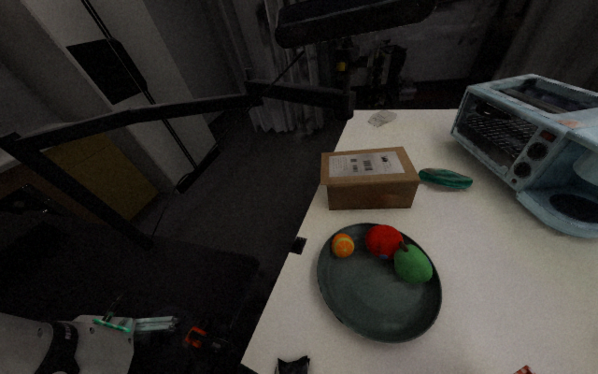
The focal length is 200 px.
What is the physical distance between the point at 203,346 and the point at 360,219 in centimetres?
47.6

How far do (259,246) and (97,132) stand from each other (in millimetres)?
1193

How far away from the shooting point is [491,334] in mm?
347

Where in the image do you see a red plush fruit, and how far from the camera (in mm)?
[381, 247], 427 mm

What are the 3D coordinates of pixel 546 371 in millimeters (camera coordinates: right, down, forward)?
(387, 289, 306)

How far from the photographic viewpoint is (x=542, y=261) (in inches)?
16.29

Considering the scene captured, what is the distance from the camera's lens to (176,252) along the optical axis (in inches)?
23.44

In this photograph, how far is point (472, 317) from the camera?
368 millimetres

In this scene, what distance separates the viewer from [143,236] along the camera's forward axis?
59.5 centimetres

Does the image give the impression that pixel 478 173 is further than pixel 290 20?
Yes

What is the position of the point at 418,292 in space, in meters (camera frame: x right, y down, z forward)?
(0.248, 0.219, 0.407)

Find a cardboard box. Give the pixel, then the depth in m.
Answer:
(378, 191), 0.529 m

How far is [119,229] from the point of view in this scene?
53.9cm

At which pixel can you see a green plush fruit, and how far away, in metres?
(406, 259), 0.392 metres

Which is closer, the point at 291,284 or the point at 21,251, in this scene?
the point at 291,284

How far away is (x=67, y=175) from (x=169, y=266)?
1.050 ft

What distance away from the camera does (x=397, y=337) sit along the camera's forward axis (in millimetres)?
348

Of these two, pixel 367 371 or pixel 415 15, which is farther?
pixel 367 371

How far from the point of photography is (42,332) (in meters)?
0.28

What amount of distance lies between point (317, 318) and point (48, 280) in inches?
32.45
